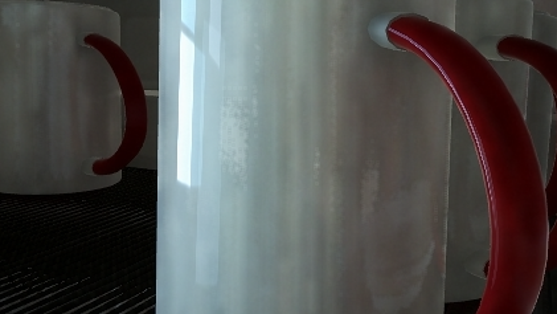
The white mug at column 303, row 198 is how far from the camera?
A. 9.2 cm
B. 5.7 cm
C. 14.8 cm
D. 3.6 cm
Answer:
C
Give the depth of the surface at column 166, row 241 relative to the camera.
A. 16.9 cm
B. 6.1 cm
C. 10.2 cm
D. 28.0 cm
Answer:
A
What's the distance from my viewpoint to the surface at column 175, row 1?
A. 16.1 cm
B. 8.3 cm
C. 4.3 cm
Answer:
A
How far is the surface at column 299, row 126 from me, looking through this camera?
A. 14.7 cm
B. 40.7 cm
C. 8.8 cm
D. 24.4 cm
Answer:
A
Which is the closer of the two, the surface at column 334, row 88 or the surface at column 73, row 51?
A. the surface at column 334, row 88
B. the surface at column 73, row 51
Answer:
A
